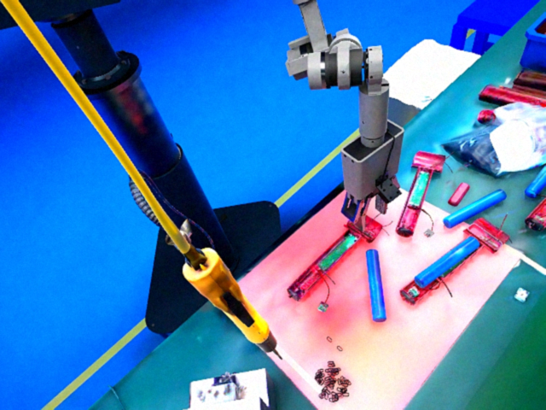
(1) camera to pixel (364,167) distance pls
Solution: 22.7 inches
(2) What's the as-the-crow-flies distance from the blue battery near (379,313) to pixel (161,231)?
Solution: 46.4 inches
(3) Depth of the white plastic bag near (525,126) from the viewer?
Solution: 30.8 inches
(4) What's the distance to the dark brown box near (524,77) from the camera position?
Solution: 39.2 inches
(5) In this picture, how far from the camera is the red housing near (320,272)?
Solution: 30.2 inches
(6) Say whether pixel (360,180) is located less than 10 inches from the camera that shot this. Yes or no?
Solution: no
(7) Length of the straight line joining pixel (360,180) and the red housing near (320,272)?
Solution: 9.7 inches
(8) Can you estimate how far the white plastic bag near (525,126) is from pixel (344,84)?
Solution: 20.5 inches
